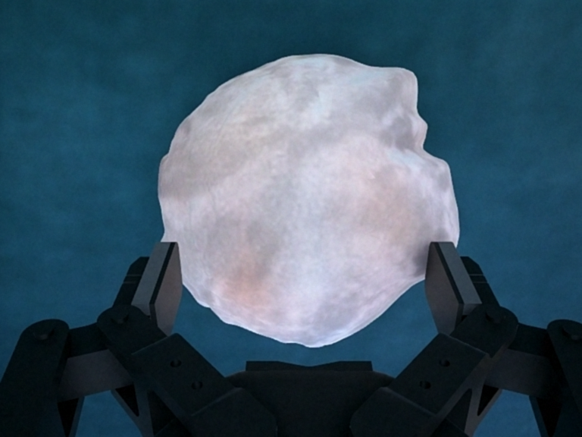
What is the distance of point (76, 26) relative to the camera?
0.247 m

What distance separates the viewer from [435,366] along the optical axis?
0.132m

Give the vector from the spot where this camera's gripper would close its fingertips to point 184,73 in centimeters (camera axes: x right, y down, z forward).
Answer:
(-5.2, -7.7, 5.1)

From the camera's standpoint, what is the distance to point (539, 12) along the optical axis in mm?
243

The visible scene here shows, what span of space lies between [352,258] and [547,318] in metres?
0.180

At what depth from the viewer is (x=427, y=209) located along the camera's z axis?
7.77 inches

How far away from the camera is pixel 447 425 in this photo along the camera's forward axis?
125mm

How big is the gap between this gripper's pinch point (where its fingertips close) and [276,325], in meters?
0.028

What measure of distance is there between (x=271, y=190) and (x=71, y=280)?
0.543 ft

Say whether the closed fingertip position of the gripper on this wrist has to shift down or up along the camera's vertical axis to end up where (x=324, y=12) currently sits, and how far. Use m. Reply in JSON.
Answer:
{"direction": "up", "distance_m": 0.100}

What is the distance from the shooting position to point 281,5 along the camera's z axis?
0.242 meters

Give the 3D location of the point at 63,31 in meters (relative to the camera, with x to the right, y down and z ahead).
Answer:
(-0.097, -0.080, 0.248)

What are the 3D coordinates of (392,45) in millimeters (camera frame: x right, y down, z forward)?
(44, -75, 250)

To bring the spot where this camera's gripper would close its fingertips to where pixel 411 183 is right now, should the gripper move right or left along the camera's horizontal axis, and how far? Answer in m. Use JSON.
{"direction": "right", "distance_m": 0.036}

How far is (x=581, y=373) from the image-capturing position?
0.137 m

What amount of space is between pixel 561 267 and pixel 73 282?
0.849 ft

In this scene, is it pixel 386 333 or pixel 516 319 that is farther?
pixel 386 333

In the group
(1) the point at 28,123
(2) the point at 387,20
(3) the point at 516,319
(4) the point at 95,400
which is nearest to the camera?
(3) the point at 516,319

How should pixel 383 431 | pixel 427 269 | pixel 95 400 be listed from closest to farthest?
pixel 383 431
pixel 427 269
pixel 95 400

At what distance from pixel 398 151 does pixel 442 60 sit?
0.248 feet

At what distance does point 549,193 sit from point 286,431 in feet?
0.698

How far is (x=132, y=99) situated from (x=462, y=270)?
0.166m

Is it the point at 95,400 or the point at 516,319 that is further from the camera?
the point at 95,400

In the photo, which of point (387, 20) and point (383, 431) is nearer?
point (383, 431)

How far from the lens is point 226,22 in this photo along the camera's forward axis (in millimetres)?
246

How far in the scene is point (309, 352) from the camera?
1.091ft

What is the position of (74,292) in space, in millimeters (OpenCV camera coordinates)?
(-117, 40, 313)
